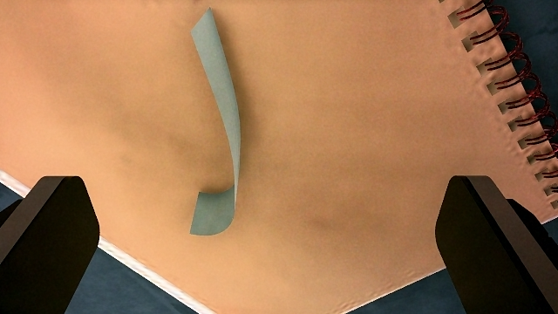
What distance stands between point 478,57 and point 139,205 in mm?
119

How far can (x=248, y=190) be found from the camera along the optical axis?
0.137 metres

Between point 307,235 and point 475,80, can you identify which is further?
point 307,235

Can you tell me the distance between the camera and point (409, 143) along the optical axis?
126mm

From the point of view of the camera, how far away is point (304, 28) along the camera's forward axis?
0.343 feet

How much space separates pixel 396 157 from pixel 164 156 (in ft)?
0.249

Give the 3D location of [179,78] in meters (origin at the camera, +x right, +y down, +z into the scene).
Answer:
(-0.029, -0.022, 0.113)

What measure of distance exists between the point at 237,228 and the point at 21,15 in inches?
3.68

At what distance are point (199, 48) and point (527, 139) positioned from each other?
10.5 centimetres

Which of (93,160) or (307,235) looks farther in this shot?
(307,235)

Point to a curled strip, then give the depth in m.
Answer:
(211, 208), 0.131 m

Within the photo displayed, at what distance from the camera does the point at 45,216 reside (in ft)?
0.251

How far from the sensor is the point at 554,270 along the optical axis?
0.065m

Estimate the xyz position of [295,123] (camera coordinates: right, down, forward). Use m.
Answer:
(0.005, -0.010, 0.121)

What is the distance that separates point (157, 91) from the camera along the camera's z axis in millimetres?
115

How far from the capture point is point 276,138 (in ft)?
0.408

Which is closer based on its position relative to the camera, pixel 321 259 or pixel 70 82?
pixel 70 82

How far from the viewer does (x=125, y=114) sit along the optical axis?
4.70 inches
